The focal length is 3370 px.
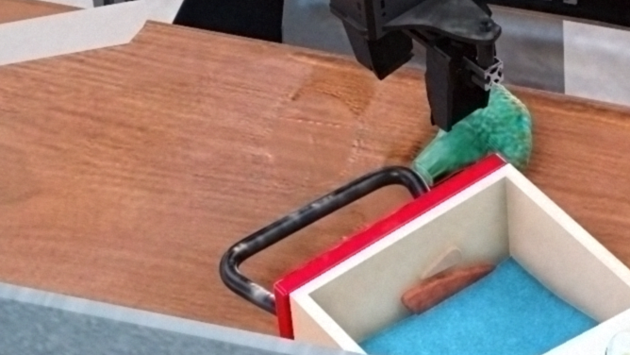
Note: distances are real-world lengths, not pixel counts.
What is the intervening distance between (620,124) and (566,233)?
16.6 centimetres

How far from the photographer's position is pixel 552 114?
150.9 cm

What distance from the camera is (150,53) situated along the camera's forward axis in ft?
5.098

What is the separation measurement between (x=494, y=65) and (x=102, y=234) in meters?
0.204

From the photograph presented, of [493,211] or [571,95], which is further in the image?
[571,95]

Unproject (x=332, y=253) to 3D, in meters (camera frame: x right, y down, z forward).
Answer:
(0.007, 0.030, 1.345)

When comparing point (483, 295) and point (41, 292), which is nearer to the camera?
point (41, 292)

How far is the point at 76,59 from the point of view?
1555 mm

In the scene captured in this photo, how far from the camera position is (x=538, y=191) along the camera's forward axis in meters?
1.360

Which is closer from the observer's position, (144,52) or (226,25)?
(144,52)

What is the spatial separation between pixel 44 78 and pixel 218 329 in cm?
50.8

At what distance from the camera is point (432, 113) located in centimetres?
142.2

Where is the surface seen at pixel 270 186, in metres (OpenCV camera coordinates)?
(-0.020, 0.004, 1.490)

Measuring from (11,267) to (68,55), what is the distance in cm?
13.2

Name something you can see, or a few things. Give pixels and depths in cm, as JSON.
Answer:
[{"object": "drawer", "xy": [358, 289], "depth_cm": 135.0}]

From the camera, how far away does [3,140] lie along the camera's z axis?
1.522 m

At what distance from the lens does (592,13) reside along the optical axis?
1.610 meters

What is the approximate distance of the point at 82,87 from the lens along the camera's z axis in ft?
5.058
